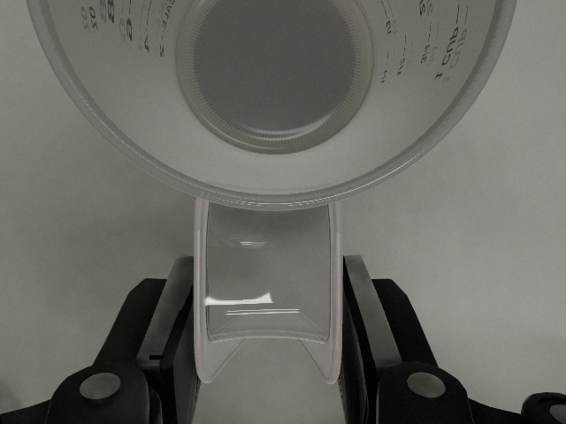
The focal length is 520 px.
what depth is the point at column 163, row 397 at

about 8.1 cm

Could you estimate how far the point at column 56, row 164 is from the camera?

about 17.7 cm

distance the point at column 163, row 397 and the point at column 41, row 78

about 13.4 cm

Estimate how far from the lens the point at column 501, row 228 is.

about 18.0 cm

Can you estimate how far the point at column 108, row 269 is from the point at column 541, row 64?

about 16.2 cm

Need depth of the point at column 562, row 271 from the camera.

about 18.2 cm

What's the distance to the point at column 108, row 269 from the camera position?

about 18.0 cm

